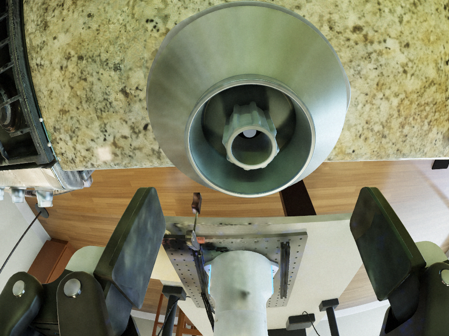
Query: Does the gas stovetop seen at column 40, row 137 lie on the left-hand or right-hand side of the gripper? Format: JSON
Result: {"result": "left"}
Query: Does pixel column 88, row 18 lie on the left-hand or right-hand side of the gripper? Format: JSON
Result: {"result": "left"}
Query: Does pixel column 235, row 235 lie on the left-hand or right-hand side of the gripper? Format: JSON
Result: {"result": "left"}
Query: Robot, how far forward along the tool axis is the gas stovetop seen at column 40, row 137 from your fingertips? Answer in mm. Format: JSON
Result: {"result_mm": 168}
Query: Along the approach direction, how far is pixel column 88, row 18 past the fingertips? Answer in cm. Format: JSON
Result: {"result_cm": 18.0}
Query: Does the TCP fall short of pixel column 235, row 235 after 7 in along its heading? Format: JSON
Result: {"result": true}
